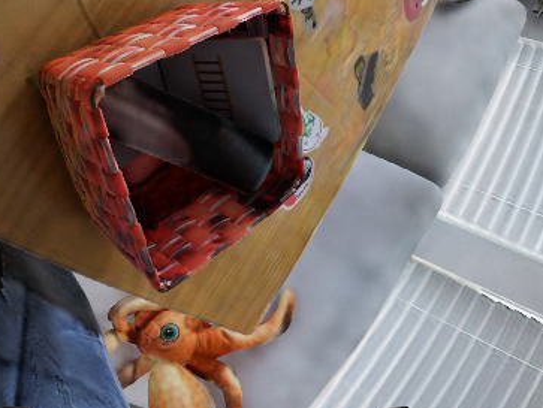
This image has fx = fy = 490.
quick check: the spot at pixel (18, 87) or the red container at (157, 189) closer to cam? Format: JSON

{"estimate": "spot at pixel (18, 87)"}

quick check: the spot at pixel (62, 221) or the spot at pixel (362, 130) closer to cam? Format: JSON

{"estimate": "spot at pixel (62, 221)"}

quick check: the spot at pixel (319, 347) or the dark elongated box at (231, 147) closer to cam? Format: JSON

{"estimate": "dark elongated box at (231, 147)"}

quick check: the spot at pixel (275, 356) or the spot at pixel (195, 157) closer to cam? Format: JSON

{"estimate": "spot at pixel (195, 157)"}

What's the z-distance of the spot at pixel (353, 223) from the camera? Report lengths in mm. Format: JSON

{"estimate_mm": 1313}

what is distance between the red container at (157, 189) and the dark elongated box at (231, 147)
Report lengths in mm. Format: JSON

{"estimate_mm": 68}

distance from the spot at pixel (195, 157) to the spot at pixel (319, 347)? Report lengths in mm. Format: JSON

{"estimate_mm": 1010}

